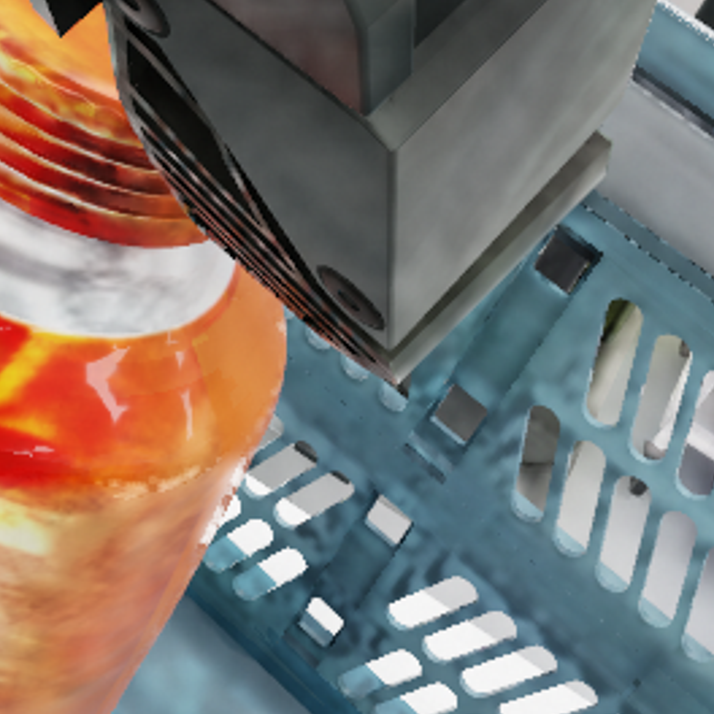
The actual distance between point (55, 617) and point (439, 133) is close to 10.7 cm.
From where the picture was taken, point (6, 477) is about 13.5 cm away.
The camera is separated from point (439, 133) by 6.4 cm.
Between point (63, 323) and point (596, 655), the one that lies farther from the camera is point (596, 655).
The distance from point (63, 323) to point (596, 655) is 22.9 cm.
